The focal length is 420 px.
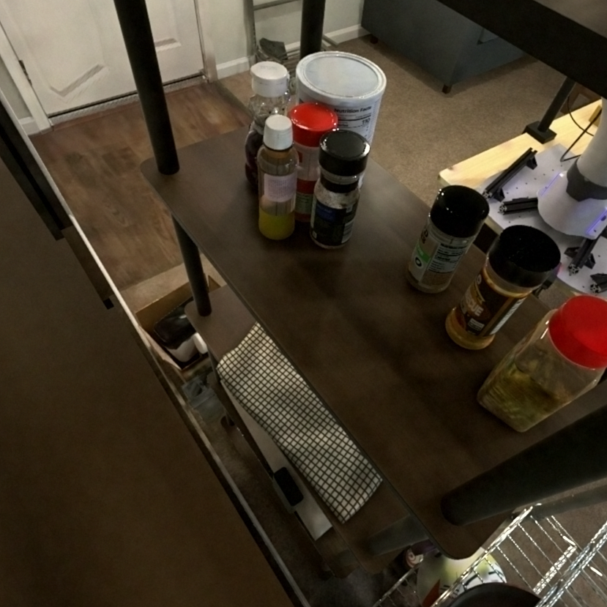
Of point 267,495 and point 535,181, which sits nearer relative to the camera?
point 535,181

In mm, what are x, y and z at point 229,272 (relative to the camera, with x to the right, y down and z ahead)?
(-85, -36, 497)

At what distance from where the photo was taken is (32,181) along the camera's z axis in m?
1.760

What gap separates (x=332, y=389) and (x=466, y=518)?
16.2 centimetres

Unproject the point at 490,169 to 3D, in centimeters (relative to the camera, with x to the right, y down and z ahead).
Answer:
(54.5, -39.0, 122.1)

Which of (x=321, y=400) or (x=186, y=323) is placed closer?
(x=321, y=400)

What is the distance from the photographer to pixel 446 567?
0.925 metres

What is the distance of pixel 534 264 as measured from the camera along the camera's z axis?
348 mm

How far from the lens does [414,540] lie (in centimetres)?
45.0

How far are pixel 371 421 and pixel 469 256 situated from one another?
0.265 meters

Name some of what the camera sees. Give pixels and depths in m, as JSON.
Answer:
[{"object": "seasoning shaker", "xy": [432, 271], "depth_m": 0.468}, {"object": "dark spice jar", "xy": [336, 197], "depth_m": 0.462}]

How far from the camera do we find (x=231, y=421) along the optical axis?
1.407 m

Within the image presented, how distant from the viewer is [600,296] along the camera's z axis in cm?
97.1

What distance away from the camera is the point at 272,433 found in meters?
0.732

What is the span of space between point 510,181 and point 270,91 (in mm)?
950

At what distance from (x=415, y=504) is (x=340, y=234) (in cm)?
30.0

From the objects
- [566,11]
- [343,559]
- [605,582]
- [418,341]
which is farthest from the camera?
[605,582]

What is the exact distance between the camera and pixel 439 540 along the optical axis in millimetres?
348
